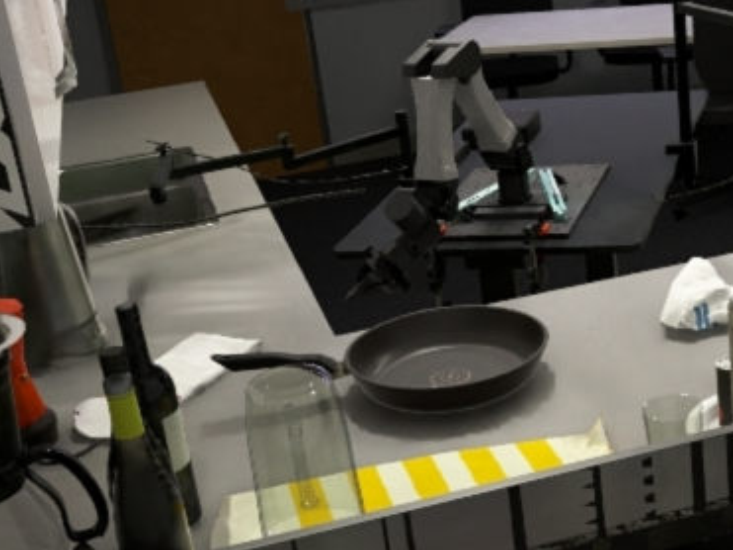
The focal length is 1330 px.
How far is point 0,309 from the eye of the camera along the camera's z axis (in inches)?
76.72

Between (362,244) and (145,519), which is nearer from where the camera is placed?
(145,519)

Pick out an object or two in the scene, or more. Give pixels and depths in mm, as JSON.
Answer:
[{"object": "wine bottle", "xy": [143, 487], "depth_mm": 1466}, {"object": "white cloth", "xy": [712, 295], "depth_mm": 2089}, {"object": "dark frying pan", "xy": [490, 361], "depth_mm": 2074}]

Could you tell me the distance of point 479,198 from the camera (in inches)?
104.70

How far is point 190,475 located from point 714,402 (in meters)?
0.71

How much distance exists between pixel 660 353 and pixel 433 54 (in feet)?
2.34

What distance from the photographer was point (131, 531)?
1.47 meters

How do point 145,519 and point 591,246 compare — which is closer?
point 145,519

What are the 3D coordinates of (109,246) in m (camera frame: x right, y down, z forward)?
(-0.550, -0.061, 2.950)

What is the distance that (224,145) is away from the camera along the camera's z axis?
3.70 meters

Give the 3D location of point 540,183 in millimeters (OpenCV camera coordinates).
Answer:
(364, -193, 2778)

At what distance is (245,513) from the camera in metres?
1.73

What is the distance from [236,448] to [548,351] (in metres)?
0.52

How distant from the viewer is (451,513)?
1522mm

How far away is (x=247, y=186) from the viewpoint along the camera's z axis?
3260mm

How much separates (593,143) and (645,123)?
0.617 feet

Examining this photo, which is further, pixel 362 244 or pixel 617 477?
pixel 362 244

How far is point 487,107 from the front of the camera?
2.47m
